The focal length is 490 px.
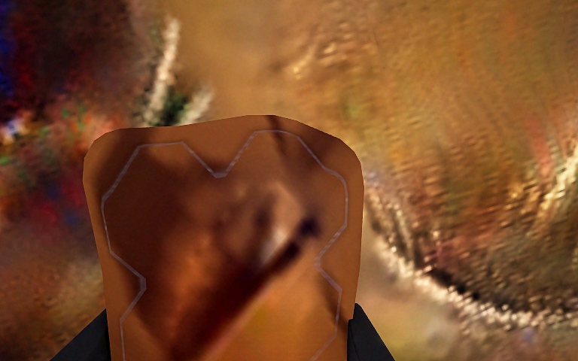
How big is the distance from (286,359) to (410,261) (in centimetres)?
13.9

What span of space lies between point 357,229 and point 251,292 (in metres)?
0.02

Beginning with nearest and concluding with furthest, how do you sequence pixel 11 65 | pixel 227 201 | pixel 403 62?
pixel 227 201
pixel 11 65
pixel 403 62

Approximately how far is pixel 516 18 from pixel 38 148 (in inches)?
8.39

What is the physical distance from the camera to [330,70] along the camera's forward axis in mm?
212

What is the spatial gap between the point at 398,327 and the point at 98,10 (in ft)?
0.63

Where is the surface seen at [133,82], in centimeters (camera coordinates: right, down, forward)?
(-6.2, -3.9, 19.9)

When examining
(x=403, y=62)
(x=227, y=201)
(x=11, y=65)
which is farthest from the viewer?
(x=403, y=62)

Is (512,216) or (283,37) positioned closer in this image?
(283,37)

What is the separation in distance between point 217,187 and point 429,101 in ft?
0.52

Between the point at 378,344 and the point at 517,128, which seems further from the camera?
the point at 517,128

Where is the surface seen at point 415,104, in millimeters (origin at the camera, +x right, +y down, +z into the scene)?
(56, -33, 218)

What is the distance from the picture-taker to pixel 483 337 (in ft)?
0.79

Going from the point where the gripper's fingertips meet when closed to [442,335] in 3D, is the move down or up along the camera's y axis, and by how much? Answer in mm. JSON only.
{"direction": "down", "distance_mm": 43}

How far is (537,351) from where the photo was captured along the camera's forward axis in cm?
24.2

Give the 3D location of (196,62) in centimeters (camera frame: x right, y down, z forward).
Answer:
(-3.8, -4.9, 20.4)

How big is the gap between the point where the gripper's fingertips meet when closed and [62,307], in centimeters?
12.6

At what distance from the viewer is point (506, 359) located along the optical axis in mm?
242

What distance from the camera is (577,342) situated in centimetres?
24.2

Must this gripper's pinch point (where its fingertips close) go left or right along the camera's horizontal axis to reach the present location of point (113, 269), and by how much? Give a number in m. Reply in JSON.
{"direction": "left", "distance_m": 0.020}

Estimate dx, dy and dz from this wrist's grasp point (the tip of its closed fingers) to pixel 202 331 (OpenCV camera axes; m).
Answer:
(-0.005, -0.002, -0.015)

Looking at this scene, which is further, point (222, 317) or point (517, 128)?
point (517, 128)

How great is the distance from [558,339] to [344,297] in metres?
0.20

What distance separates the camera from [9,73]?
19.5 cm

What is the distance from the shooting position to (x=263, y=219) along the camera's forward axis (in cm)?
8.8

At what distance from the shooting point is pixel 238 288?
0.09m

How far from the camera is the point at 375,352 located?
0.09 metres
